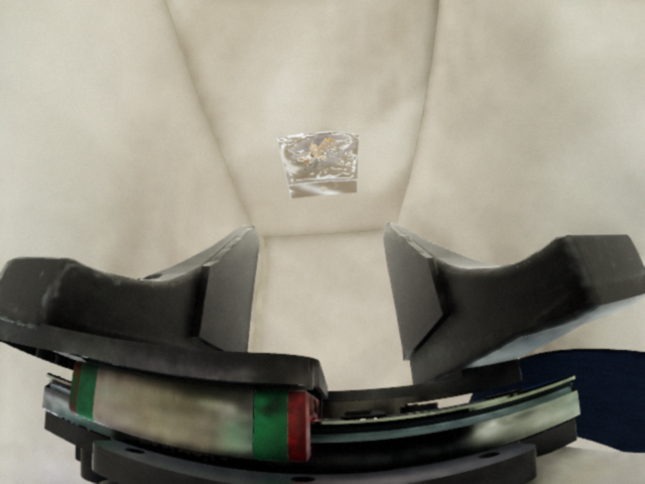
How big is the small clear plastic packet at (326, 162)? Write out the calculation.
True size ~ 5.7 cm
Endpoints: (283, 167), (358, 160)
Size in pixels = sqrt((358 - 283)**2 + (167 - 160)**2) = 75 px
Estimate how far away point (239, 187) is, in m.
0.234
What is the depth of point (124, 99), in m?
0.108
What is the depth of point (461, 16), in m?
0.089
